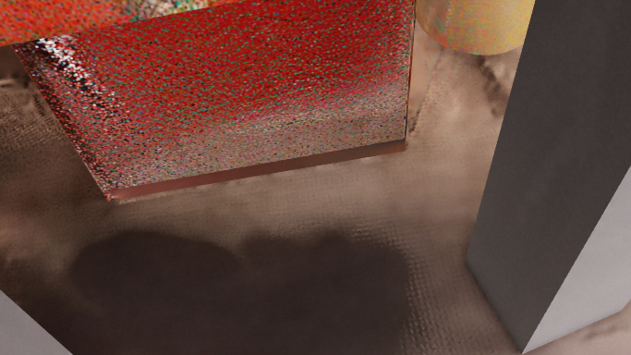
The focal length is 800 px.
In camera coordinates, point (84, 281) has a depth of 109 cm.
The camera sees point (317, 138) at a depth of 107 cm.
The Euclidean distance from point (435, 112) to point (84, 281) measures 56 cm.
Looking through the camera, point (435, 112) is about 120 cm away.
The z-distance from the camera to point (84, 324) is 106 cm.
